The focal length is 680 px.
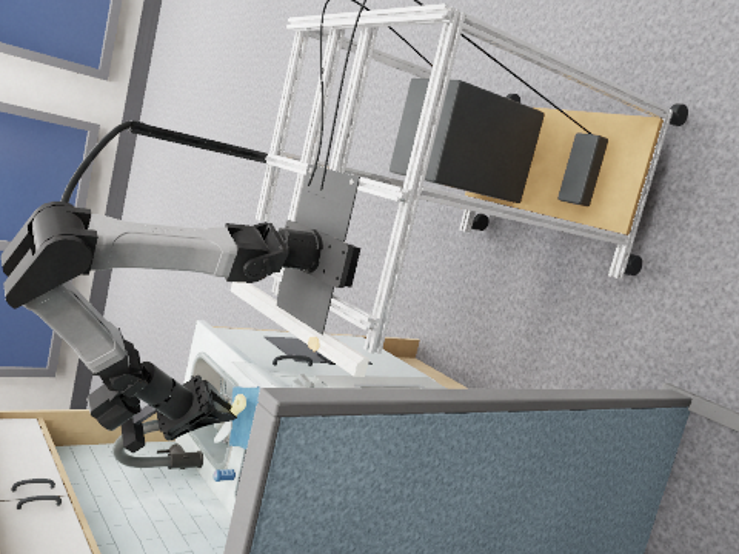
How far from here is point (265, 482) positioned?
73.7 cm

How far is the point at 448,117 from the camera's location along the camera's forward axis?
1.338m

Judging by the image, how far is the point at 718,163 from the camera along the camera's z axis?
4.117 feet

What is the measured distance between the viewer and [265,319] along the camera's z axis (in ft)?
8.454

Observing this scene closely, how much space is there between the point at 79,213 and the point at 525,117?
93.7 centimetres

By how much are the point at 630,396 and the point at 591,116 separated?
584 millimetres

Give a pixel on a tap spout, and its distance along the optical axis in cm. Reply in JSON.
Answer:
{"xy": [133, 463], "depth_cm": 131.1}

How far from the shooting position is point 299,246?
3.424ft

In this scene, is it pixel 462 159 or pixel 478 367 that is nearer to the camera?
pixel 462 159

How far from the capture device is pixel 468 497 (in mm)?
944

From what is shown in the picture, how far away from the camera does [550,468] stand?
1.037 metres

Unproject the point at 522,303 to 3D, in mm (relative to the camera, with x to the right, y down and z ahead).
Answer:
(358, 63, 1590)

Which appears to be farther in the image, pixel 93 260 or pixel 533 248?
pixel 533 248

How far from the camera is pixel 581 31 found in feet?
5.038

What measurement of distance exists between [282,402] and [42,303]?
15.63 inches

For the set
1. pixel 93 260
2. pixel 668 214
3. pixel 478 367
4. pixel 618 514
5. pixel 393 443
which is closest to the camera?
pixel 393 443

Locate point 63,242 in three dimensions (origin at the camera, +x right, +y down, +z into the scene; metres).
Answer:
(-0.378, -0.043, 0.843)

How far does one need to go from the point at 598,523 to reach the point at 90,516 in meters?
0.870
